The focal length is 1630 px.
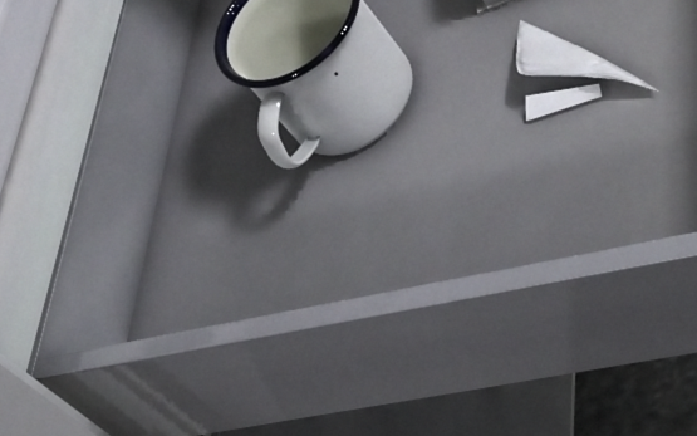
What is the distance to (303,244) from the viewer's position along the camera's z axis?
917mm

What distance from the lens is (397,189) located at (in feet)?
2.967

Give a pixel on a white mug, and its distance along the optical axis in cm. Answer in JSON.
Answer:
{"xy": [320, 43], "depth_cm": 97.1}

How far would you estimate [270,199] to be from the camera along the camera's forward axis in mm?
949

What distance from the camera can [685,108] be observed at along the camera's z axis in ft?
2.740

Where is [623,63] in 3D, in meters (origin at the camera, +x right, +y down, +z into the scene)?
(0.149, -0.084, 0.872)

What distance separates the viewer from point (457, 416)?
1.234m

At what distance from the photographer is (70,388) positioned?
2.852 ft

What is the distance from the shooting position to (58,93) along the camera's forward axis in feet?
2.969

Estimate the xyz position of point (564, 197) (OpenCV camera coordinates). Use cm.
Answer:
(11.2, -1.0, 84.3)

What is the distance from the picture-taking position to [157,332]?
0.935 meters
